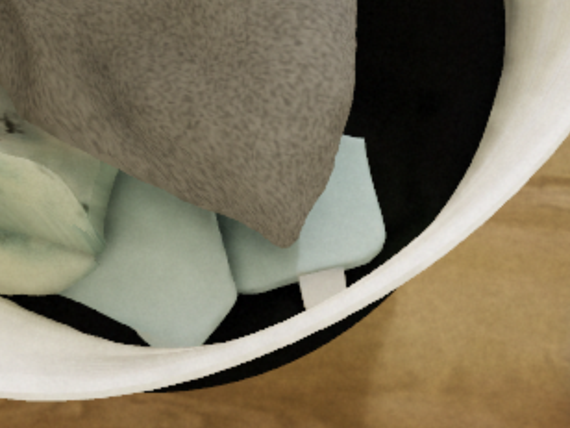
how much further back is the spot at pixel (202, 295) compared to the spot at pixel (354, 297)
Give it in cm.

14.1 cm

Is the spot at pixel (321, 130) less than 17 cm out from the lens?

Nope

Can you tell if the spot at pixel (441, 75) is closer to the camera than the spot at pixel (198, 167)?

Nope

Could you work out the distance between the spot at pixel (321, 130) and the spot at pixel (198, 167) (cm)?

5.2 cm

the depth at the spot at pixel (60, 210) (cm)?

41.2 cm

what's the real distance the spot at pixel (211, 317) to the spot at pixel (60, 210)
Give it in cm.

8.2 cm

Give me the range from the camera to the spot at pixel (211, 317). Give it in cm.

41.6 cm

